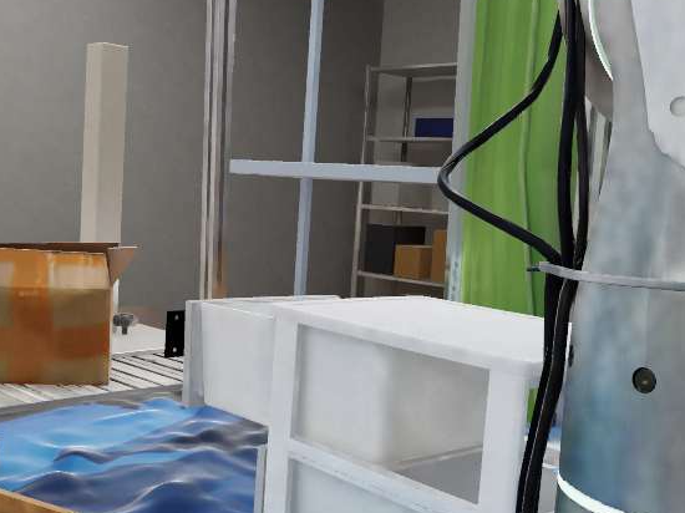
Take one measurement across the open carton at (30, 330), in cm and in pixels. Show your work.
Actual size ≈ 20.9 cm
Edge pixels: (25, 384), (40, 242)
Size in pixels = sqrt((40 - 25)^2 + (384 - 242)^2) = 143 px
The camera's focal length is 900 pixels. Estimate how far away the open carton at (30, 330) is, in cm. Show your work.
Depth = focal length * actual size / size in pixels = 900 * 20.9 / 143 = 131.5 cm
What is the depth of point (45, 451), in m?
0.919
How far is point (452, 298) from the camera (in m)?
2.034
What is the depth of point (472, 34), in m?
1.994
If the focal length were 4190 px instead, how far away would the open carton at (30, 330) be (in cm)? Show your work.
Depth = focal length * actual size / size in pixels = 4190 * 20.9 / 143 = 612.4 cm
